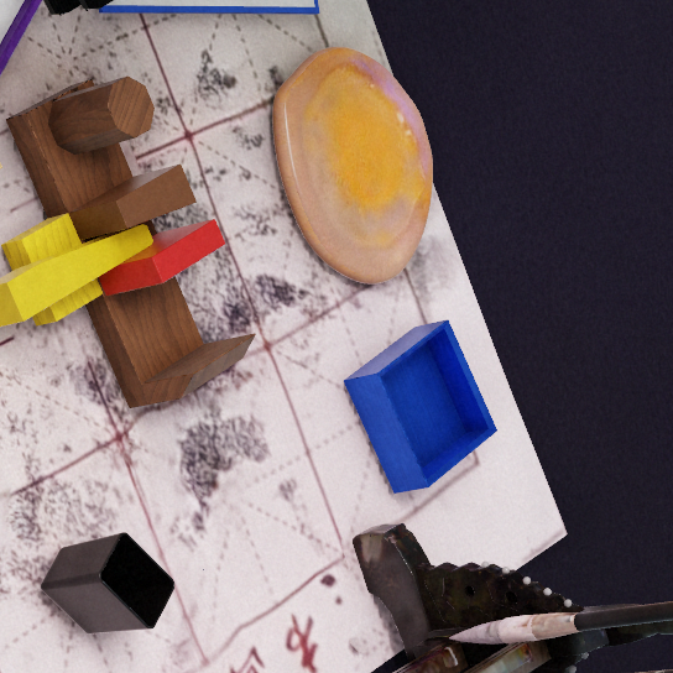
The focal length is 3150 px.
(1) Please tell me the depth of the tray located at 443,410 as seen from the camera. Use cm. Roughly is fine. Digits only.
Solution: 146
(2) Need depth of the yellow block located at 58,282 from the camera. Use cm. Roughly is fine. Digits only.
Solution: 127
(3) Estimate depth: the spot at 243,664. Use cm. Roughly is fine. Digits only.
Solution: 136
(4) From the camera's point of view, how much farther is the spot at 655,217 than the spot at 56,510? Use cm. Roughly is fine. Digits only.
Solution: 32
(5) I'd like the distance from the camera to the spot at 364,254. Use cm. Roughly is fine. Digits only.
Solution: 144
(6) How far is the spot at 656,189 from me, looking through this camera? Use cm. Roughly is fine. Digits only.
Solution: 162
